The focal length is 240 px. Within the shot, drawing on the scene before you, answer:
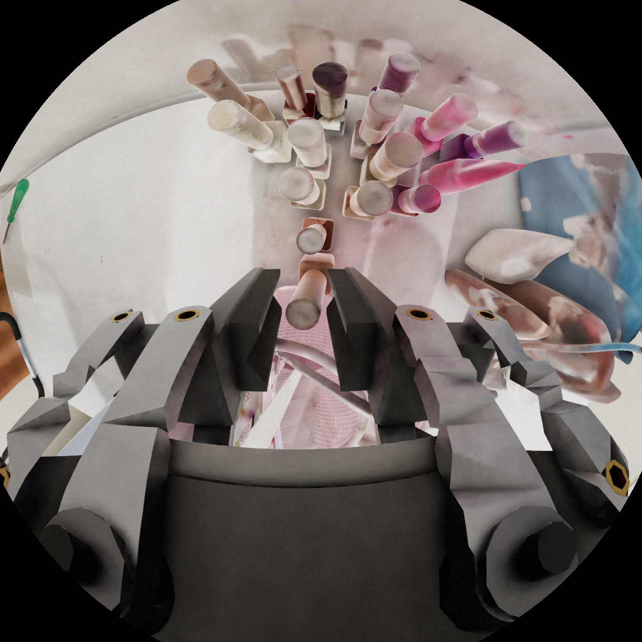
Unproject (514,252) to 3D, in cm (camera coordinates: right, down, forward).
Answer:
(11.8, -4.2, 11.1)

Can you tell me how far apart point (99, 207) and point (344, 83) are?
0.24 m

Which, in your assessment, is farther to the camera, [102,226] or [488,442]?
[102,226]

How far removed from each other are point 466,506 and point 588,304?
175 millimetres

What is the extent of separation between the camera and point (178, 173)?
5.70 inches

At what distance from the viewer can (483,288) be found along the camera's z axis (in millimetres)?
117

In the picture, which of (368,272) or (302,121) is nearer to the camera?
(302,121)

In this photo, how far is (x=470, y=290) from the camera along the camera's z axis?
127mm

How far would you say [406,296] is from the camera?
181 mm

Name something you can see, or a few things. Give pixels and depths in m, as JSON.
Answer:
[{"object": "white nail polish bottle", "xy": [315, 154], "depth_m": 0.091}, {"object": "beige nail polish bottle", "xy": [383, 164], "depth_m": 0.087}, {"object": "bright pink tube", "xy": [447, 175], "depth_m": 0.101}]

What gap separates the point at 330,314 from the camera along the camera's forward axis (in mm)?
103

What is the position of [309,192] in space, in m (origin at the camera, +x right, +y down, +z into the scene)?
(-0.004, -0.050, 0.087)

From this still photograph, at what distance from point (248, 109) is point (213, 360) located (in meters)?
0.14

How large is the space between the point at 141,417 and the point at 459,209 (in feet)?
0.66

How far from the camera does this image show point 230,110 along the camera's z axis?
0.214ft

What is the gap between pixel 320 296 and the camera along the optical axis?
0.366 ft

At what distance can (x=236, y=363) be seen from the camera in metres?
0.06

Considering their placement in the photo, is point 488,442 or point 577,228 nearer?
point 488,442
